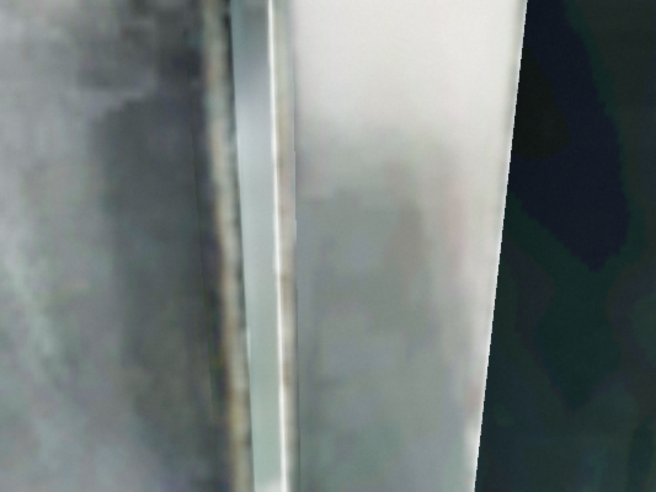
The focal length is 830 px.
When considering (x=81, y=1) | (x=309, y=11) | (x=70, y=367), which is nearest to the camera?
(x=309, y=11)

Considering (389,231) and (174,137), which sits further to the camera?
(174,137)

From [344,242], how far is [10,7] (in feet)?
0.193

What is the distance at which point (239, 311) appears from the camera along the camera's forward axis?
0.125 meters

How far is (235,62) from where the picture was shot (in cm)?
10.2

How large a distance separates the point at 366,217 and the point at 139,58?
0.051 meters

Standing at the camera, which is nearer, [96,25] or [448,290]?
[448,290]

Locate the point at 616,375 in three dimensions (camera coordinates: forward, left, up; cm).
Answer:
(17.0, -5.9, -2.7)

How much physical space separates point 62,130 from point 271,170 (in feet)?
0.164

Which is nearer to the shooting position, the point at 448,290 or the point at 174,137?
the point at 448,290

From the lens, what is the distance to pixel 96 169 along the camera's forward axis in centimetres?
11.5

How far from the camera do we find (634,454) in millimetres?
175

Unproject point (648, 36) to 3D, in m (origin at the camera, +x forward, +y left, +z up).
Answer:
(0.141, -0.055, 0.036)

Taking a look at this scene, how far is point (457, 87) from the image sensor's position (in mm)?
69

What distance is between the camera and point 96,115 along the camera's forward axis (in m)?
0.111

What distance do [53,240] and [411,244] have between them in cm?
6.4

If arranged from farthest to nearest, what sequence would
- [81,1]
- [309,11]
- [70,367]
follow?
[70,367] > [81,1] > [309,11]

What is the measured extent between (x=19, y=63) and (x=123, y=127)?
0.015 metres

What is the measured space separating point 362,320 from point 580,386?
11.3cm

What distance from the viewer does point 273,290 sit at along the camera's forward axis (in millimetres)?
80

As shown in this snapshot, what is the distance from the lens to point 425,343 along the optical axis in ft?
0.262

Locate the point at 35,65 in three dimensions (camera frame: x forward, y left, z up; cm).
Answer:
(10.7, 3.7, 2.3)

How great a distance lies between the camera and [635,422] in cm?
17.2
